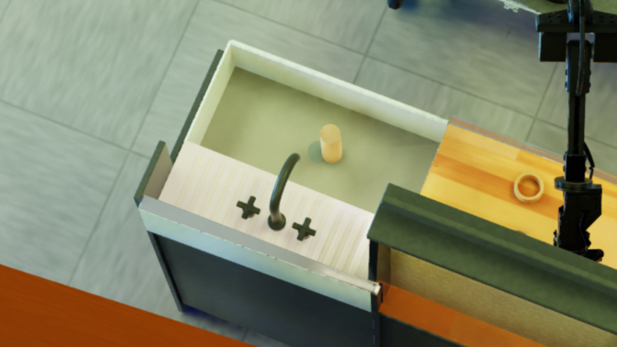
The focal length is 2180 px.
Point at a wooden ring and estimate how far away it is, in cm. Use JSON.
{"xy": [525, 174], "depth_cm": 303.1}
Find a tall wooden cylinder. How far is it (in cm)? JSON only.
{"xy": [330, 151], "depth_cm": 311.7}
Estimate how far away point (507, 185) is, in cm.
304.4
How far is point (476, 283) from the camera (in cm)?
281.5
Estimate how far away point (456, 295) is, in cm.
291.2
